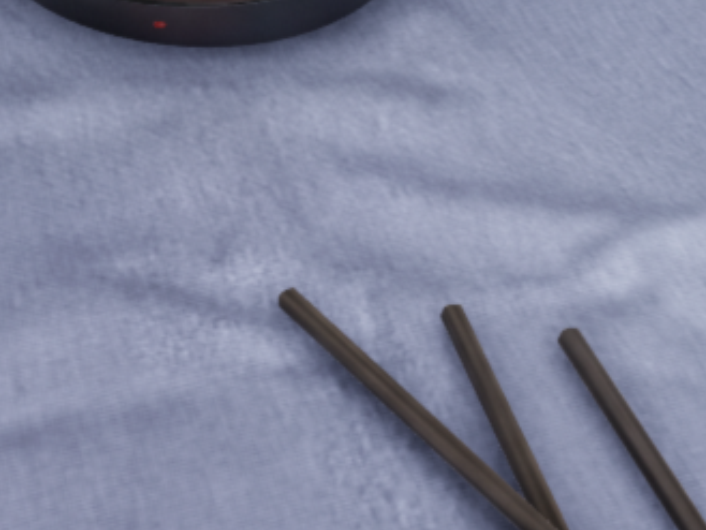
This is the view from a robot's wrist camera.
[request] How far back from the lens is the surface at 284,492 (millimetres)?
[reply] About 322 mm.
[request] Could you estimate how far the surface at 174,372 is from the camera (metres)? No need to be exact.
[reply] About 0.35 m.
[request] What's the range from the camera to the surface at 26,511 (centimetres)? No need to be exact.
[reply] About 32 cm.
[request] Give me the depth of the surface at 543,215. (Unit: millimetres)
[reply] About 395 mm.
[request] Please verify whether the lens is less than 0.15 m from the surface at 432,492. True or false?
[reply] False.
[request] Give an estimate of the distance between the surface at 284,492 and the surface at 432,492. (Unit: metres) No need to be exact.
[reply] About 0.04 m.
